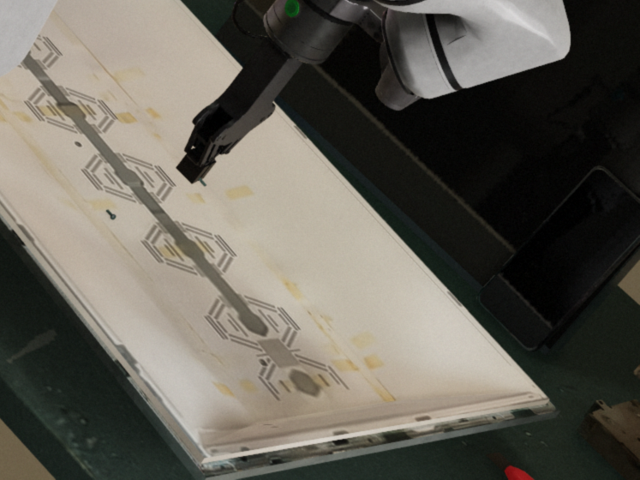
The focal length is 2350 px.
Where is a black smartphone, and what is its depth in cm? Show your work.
Position in the image: (576, 255)
Endpoints: (502, 328), (630, 190)
Apparent size = sqrt((630 - 502)**2 + (328 - 190)**2) = 188 px
Real size ~ 16.0 cm
Distance from the camera = focal length * real size / apparent size = 2350 * 16.0 / 188 = 200.0 cm
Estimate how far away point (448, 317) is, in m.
1.87
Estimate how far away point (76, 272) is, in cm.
166.8
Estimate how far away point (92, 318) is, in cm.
162.1
